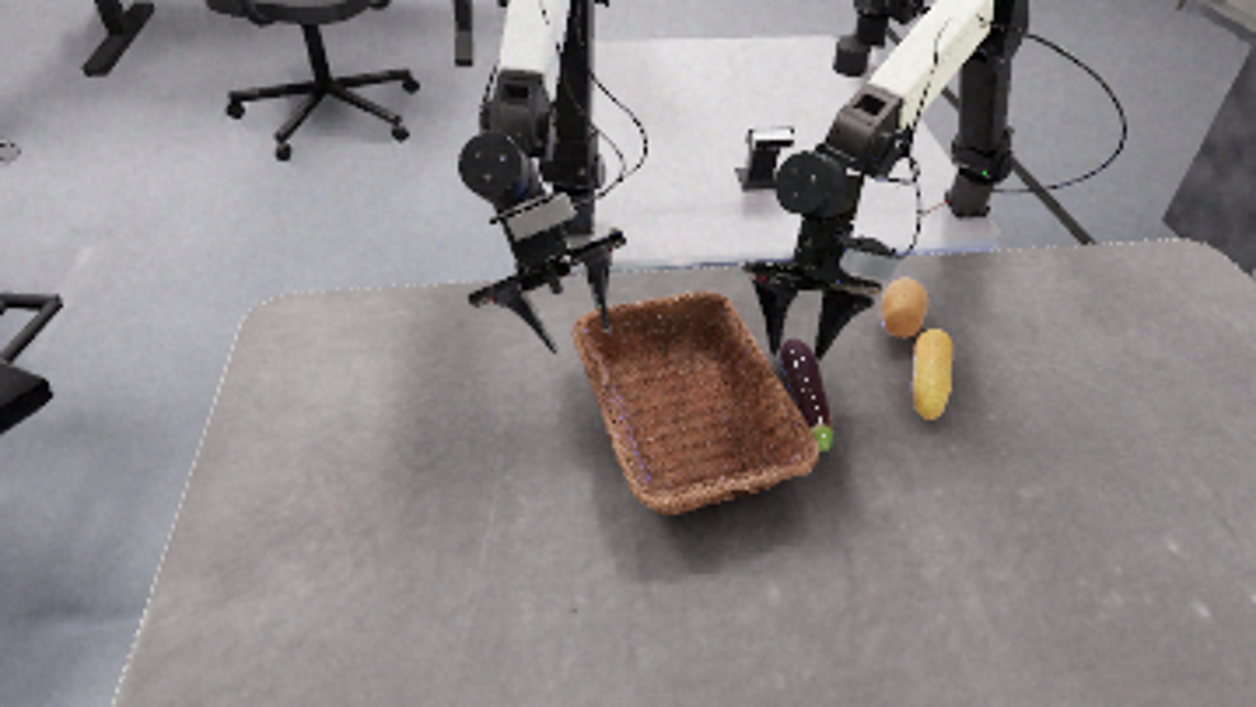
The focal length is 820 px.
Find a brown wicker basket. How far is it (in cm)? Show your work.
Location: (669, 439)
Endpoints: (605, 427), (769, 366)
Size in pixels = √((769 - 605)² + (427 - 366)²) = 175 px
Actual size ≈ 19.5 cm
Depth = focal length · actual size / size in pixels = 820 · 19.5 / 175 = 91.4 cm
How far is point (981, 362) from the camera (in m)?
1.03
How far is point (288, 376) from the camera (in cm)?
93.3
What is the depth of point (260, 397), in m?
0.91
